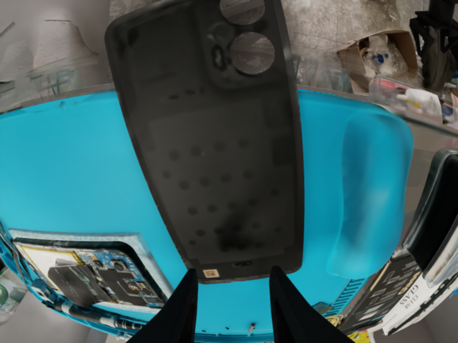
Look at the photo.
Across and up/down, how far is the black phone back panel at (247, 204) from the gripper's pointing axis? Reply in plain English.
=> It's 0.7 cm right and 2.9 cm up in the gripper's frame.
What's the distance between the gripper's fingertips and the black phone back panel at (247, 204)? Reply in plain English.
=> 3.7 cm from the fingertips.
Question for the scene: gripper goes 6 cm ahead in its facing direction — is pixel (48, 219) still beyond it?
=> no
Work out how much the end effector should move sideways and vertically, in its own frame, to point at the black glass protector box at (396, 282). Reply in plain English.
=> Shift 17.1 cm right and 7.8 cm down.
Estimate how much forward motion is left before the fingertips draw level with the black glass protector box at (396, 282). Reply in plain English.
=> Approximately 1.6 cm.
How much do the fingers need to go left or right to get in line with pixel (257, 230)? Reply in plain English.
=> I'd say 1.3 cm right.
